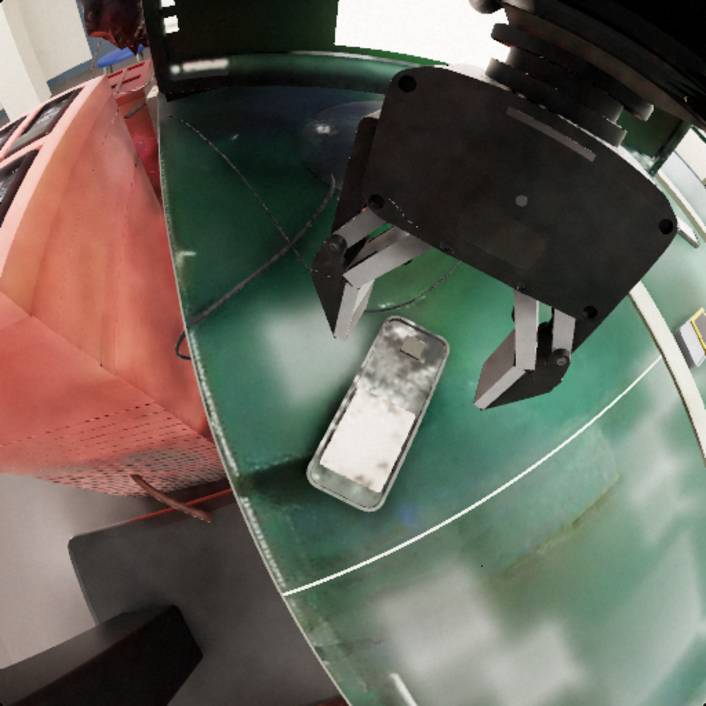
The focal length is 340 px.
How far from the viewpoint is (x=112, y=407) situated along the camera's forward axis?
0.28 m

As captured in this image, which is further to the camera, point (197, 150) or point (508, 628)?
point (197, 150)

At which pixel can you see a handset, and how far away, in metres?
(399, 406), 0.204 metres

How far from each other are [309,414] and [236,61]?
0.28 m

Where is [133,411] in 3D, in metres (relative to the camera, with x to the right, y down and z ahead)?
(-0.227, 0.061, 0.300)

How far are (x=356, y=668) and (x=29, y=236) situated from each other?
0.32m

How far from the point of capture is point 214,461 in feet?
2.04

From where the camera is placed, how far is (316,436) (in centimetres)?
20.2

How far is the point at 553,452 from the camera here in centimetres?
20.9

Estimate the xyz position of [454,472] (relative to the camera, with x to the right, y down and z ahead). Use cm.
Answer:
(6.4, 7.5, 20.0)

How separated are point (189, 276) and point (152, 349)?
0.460 ft

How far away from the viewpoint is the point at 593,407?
226 mm

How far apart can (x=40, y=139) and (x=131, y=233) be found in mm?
161

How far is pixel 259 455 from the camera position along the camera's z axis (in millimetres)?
194

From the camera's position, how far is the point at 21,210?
0.12 m

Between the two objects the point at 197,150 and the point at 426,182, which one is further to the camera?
the point at 197,150

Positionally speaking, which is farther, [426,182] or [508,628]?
[508,628]

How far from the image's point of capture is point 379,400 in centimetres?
20.1
